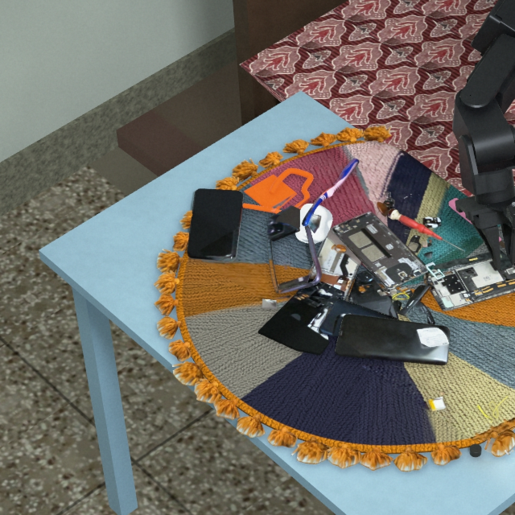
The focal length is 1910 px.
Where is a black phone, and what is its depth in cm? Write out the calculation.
Pixel: (208, 240)
Edges: (190, 221), (240, 227)
Apparent size = √((240 - 190)² + (227 - 221)²) = 50 px
True size ≈ 7.6 cm
Depth = focal length × true size / apparent size = 1910 × 7.6 / 50 = 290.3 cm
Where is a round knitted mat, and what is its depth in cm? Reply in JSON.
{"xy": [346, 425], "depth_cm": 257.4}
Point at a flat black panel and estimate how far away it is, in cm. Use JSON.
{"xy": [290, 326], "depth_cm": 270.1}
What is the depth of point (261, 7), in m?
3.355
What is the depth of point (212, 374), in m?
2.650
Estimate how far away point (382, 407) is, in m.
2.592
